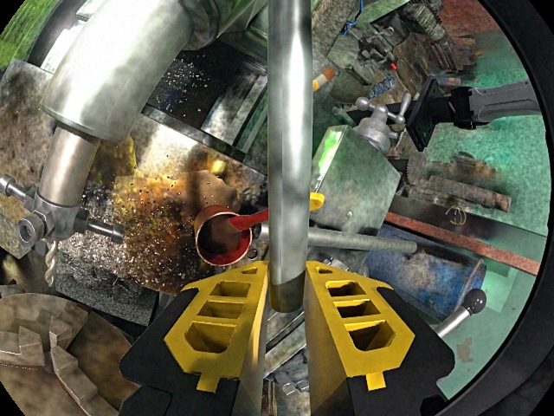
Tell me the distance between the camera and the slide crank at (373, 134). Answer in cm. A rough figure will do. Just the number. 28
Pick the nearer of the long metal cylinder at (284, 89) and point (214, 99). long metal cylinder at (284, 89)
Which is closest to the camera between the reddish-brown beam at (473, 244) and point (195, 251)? point (195, 251)
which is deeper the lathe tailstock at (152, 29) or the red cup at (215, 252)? red cup
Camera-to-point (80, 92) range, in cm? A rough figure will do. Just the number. 7
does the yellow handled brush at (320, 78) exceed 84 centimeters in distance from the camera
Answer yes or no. No
